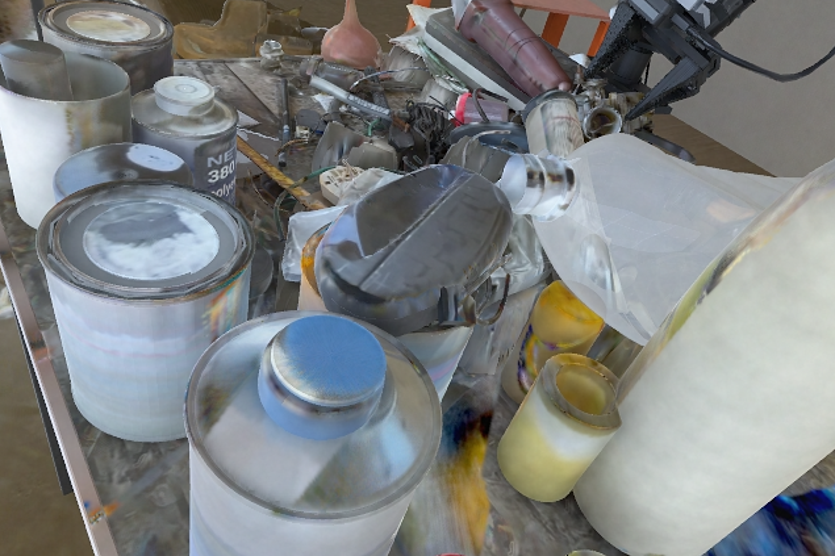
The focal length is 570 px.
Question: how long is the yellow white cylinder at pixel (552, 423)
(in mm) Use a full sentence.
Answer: Judging from the image, the yellow white cylinder at pixel (552, 423) is about 100 mm long.

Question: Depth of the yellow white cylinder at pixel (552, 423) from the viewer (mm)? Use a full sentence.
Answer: Seen from the camera, the yellow white cylinder at pixel (552, 423) lies at a depth of 335 mm.

